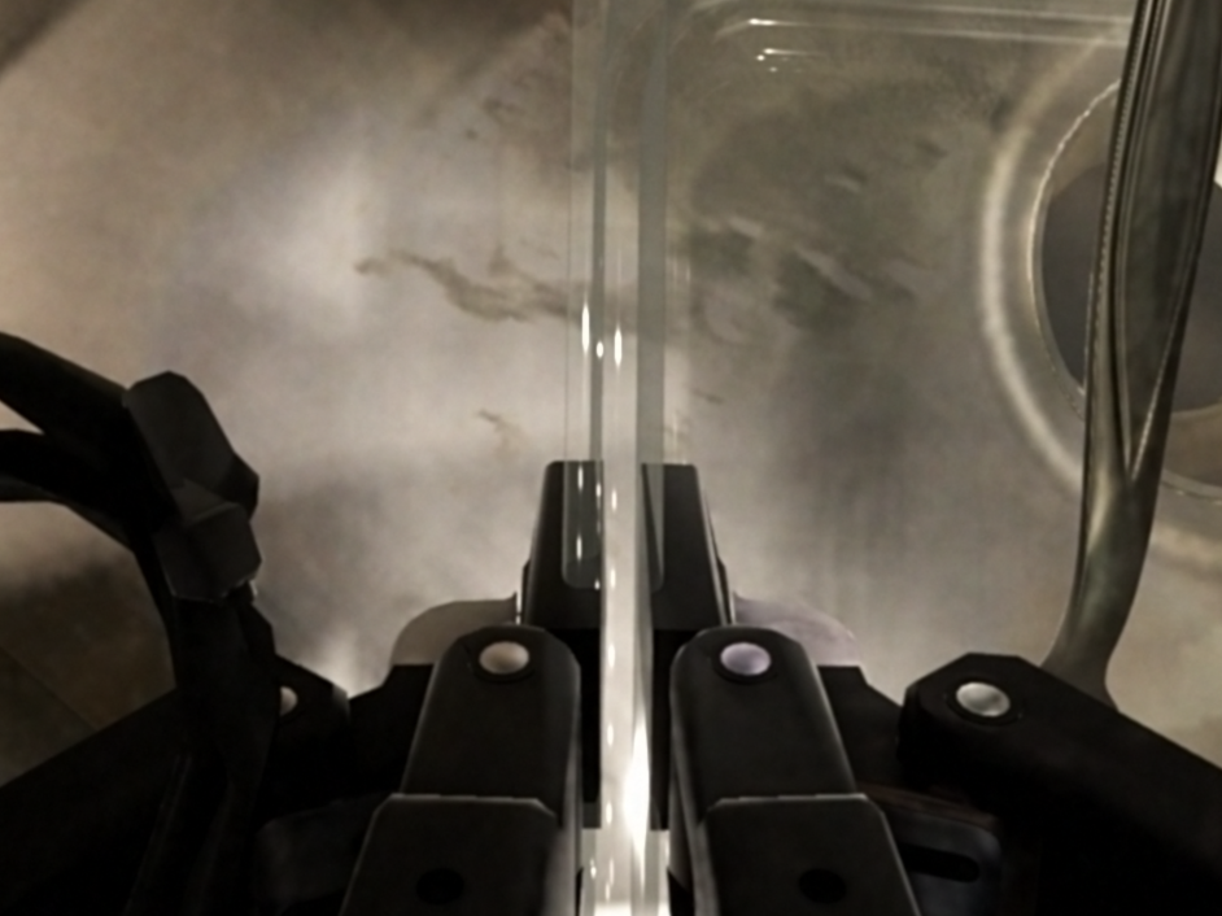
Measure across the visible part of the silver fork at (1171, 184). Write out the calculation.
Physical span ~ 1.3 cm
Endpoints: (1104, 173), (1212, 192)
Span in pixels = sqrt((1212 - 1104)**2 + (192 - 173)**2) = 110 px
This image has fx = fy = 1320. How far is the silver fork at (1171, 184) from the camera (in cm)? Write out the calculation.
Distance from the camera = focal length * physical span / span in pixels = 1320 * 1.3 / 110 = 15.6 cm
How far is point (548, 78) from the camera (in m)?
0.239
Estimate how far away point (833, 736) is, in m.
0.099
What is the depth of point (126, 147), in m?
0.223
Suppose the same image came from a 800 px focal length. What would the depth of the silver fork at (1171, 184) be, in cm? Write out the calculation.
Distance from the camera = focal length * physical span / span in pixels = 800 * 1.3 / 110 = 9.5 cm
